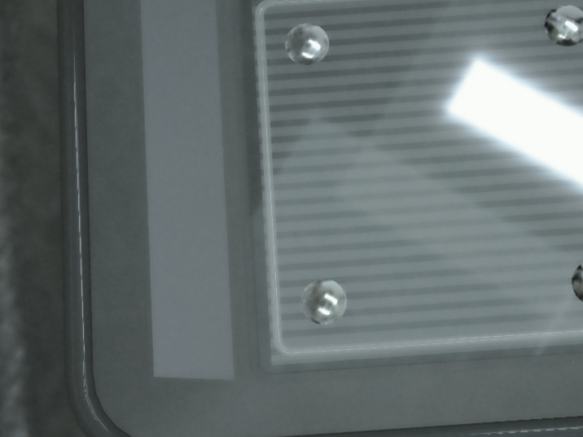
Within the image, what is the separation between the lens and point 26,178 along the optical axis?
179mm

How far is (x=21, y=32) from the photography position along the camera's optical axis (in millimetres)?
186

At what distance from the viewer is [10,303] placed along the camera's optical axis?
0.175 metres

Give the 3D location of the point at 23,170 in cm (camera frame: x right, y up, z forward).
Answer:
(-5.4, 0.9, 18.0)

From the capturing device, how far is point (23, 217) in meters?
0.178

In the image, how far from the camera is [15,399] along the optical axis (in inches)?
6.74

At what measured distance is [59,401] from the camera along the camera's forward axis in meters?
0.171

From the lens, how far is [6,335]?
0.569 feet

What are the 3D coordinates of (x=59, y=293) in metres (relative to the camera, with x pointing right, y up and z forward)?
(-0.046, -0.015, 0.174)

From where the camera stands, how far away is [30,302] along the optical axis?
0.174m

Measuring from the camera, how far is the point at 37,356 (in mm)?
172
